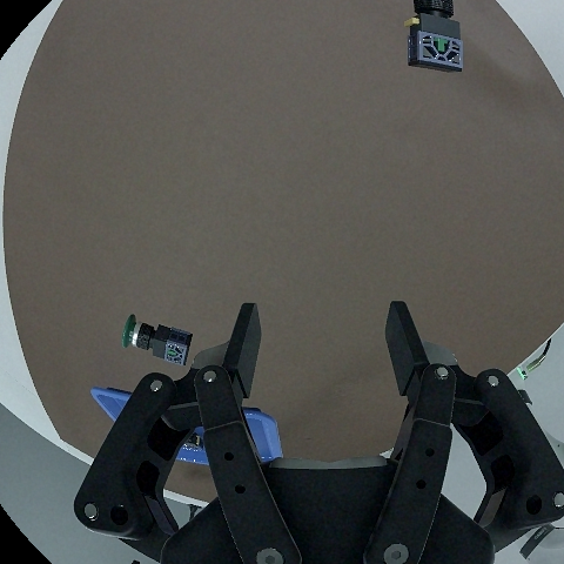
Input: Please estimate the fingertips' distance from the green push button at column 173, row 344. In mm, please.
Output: 204 mm
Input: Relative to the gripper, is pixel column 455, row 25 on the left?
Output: No
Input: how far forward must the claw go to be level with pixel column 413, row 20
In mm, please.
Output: 91 mm
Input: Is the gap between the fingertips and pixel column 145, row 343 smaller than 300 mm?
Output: Yes
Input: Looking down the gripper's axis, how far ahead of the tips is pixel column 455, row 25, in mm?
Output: 88 mm
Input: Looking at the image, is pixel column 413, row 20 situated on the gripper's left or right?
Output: Right
